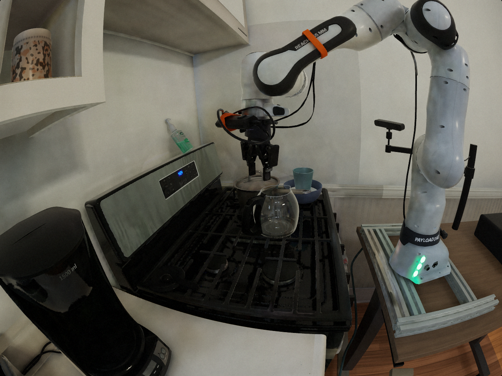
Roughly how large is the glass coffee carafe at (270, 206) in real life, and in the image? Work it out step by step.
Real size ≈ 17.6 cm
Edge pixels: (270, 185), (270, 237)
Size in the image = 237 - 185 = 52 px
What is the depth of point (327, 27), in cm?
33.2
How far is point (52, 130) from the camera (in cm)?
37.1
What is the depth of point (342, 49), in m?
0.839
